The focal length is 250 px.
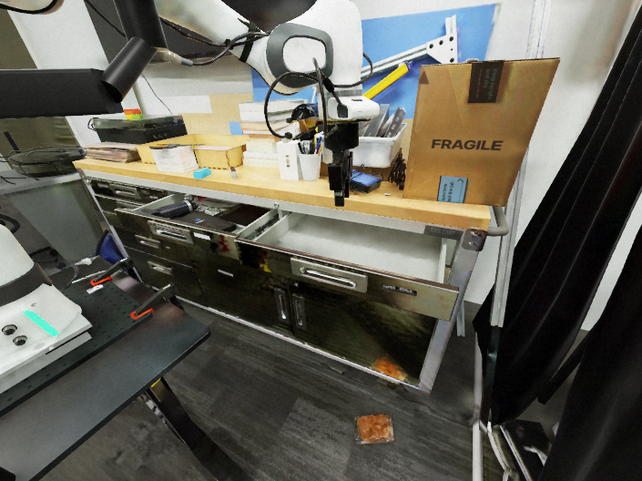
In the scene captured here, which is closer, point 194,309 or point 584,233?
point 584,233

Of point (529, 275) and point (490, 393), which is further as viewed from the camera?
point (529, 275)

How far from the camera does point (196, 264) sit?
1284 millimetres

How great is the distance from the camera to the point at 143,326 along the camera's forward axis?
59.5cm

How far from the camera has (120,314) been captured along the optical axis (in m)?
0.61

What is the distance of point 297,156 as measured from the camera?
852 millimetres

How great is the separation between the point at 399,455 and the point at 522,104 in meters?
1.22

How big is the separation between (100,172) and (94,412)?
1.21 meters

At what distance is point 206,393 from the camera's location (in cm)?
121.9

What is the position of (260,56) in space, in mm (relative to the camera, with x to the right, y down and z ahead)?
(-114, -355, 497)

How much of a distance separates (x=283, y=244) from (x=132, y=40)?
649 millimetres

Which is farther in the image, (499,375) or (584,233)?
(499,375)

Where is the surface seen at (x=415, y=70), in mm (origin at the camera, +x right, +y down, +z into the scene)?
(444, -786, 1174)

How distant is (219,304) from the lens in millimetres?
1389

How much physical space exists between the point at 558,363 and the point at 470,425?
1.692 ft

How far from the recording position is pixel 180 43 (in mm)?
1505

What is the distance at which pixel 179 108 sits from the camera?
1920mm
